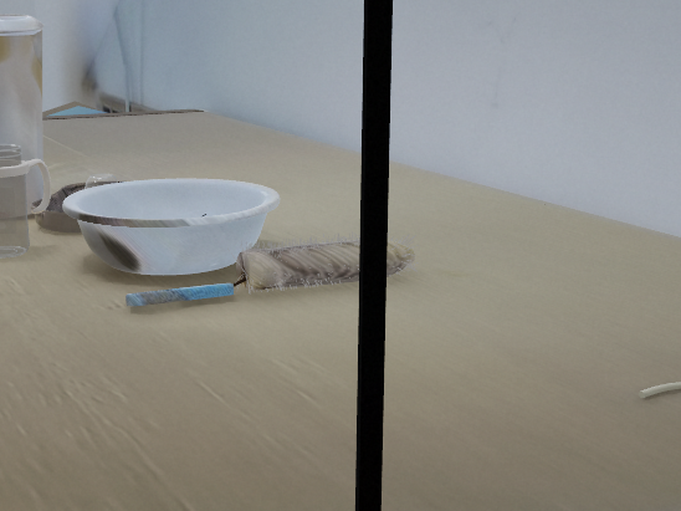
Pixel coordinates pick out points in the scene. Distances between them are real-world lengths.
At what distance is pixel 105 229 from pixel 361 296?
612mm

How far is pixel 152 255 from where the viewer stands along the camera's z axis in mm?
922

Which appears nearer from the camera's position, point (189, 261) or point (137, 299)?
point (137, 299)

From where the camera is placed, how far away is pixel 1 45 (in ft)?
3.65

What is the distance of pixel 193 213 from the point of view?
107.2 centimetres

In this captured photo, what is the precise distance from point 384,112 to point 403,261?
60.0cm

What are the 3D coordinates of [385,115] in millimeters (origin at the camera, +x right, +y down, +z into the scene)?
(14, -45, 337)

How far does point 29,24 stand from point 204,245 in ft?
1.30

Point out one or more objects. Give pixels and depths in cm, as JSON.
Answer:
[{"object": "white round dish", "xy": [144, 223], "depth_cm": 89.6}, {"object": "bottle brush", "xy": [326, 260], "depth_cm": 89.8}]

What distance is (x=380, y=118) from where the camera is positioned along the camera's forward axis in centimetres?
33.7

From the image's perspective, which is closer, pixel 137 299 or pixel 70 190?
pixel 137 299

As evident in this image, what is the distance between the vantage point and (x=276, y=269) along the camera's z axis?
2.886 ft

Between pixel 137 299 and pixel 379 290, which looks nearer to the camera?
pixel 379 290

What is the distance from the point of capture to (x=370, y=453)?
36.4 centimetres

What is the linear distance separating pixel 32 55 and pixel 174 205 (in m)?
0.25

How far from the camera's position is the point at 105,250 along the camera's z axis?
0.94 m

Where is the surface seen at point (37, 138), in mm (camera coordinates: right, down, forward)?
(-341, -131, 1182)

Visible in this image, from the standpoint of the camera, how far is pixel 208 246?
92.9 centimetres
